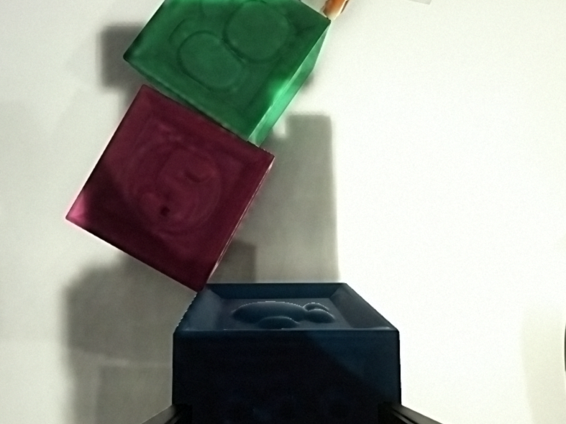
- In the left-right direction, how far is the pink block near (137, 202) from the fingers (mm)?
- For the pink block near (137, 202): 49 mm left.
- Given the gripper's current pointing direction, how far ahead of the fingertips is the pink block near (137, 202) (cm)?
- Estimated 4.7 cm.
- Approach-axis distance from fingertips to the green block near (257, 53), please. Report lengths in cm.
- Looks like 6.8 cm.
